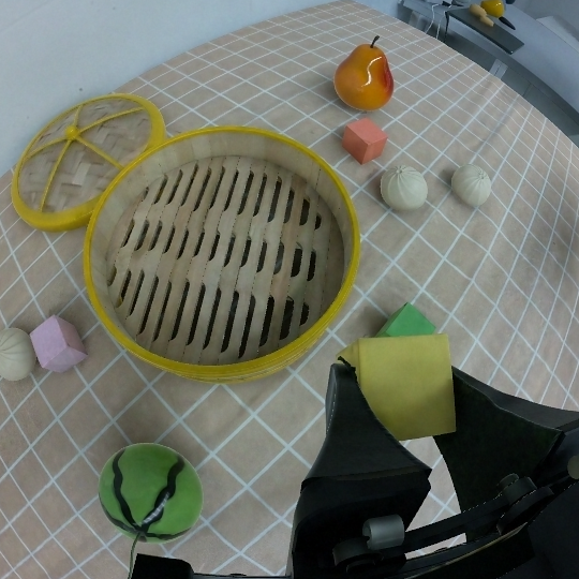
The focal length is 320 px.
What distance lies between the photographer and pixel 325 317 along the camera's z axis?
212 millimetres

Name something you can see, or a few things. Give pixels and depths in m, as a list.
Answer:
- pale pink cube (52, 343): 0.218 m
- green watermelon (151, 496): 0.156 m
- bun (396, 190): 0.303 m
- orange pear (367, 88): 0.335 m
- coral cube (370, 142): 0.317 m
- steamer basket (247, 152): 0.300 m

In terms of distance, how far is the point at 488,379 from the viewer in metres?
0.273

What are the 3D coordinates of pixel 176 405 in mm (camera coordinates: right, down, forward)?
(-93, 97, 245)

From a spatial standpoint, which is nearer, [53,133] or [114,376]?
[114,376]

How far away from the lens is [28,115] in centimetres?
29.6

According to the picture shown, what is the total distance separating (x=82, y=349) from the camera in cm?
24.4

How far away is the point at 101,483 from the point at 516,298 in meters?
0.423

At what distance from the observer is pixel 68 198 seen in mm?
282

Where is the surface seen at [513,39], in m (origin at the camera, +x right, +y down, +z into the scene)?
(0.761, -0.828, 0.668)

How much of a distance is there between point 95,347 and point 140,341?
62 millimetres

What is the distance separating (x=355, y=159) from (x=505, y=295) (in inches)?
9.05

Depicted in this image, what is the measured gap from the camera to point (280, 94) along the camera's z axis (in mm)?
383

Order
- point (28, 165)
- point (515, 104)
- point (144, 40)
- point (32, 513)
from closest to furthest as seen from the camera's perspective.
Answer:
point (32, 513) < point (28, 165) < point (144, 40) < point (515, 104)

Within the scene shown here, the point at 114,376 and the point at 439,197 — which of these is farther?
the point at 439,197

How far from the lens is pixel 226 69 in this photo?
402mm

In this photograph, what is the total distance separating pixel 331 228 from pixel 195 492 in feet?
0.775

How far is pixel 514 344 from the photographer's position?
0.287m
